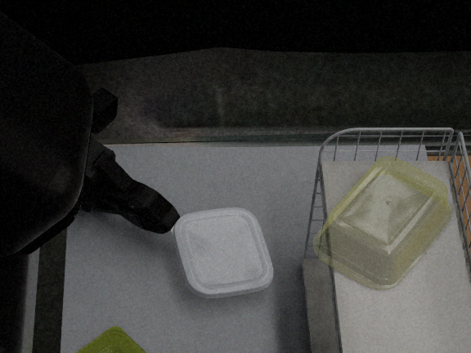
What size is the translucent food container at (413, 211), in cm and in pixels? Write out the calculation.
Physical size ≈ 14.9 cm
Edge pixels: (343, 274), (426, 173)
Size in the image = sqrt((426 - 343)^2 + (274 - 173)^2) = 131 px
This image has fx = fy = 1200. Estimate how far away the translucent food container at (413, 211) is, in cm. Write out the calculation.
Distance from the camera = focal length * physical size / size in the image = 1200 * 14.9 / 131 = 136.5 cm
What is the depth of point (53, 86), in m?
0.831
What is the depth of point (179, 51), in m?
2.446
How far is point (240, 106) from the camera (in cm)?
263.5
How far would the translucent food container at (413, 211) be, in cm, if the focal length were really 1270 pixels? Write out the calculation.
Distance from the camera = focal length * physical size / size in the image = 1270 * 14.9 / 131 = 144.5 cm
